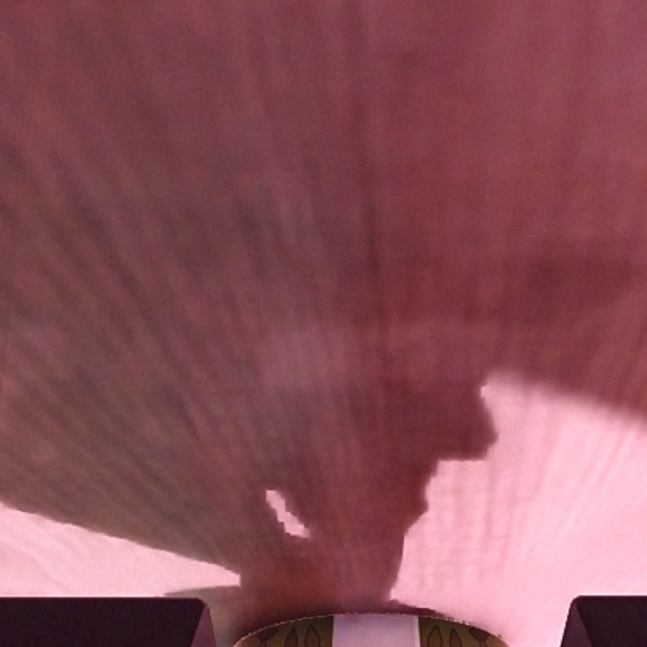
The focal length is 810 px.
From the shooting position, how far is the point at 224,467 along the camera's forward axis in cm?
12.1

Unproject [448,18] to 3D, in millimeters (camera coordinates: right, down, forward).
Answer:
(9, -23, 61)

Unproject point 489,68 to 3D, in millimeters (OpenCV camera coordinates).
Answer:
(13, -20, 65)

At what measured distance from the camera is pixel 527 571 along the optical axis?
153 millimetres

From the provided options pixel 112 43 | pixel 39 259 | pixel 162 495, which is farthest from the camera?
pixel 162 495

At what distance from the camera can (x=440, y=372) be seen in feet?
0.33

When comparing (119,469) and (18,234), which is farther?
(119,469)

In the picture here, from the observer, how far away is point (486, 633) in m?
0.18

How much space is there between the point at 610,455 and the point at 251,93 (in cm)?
7.7

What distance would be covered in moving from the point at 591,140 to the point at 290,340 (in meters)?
0.04

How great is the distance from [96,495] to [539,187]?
88 mm

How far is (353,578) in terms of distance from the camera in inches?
6.22

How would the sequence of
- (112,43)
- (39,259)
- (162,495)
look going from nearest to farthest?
(112,43) < (39,259) < (162,495)

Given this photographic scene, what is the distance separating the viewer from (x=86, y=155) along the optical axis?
0.242 feet

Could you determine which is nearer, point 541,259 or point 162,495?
point 541,259

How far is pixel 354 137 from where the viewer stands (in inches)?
2.78

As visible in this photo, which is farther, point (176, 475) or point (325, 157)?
point (176, 475)

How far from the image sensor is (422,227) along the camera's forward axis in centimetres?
7.9

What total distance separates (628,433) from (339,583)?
74 millimetres

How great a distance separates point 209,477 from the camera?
0.12m

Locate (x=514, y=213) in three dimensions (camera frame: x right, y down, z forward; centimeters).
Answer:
(1.8, -1.0, 7.7)

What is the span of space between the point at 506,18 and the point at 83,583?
0.460 ft
